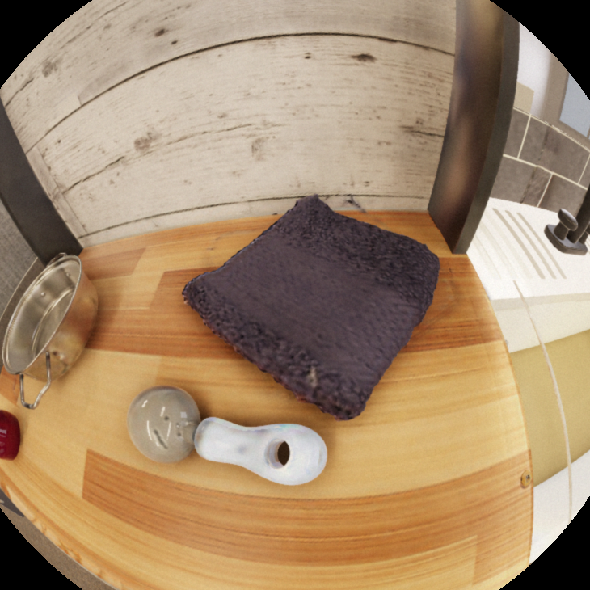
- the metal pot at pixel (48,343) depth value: 8.4 cm
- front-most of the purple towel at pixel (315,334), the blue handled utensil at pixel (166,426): the blue handled utensil
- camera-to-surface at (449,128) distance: 10.9 cm
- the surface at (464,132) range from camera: 9.6 cm
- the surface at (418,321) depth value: 10.1 cm
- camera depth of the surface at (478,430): 7.4 cm
